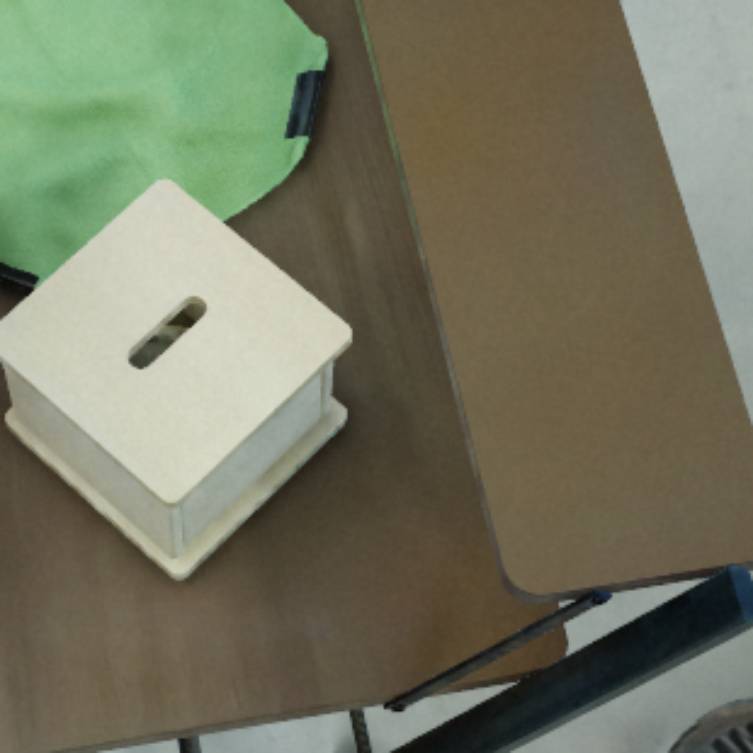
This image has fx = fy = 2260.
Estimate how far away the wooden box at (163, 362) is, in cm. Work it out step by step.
True size ≈ 18.5 cm
Opposite edges: (65, 265), (284, 483)
Size in pixels = √((284 − 65)² + (483 − 265)²) = 309 px
Depth = focal length × true size ÷ size in pixels = 2260 × 18.5 ÷ 309 = 135.3 cm
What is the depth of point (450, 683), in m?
1.261
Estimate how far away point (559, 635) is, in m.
1.288
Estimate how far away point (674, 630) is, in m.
1.188
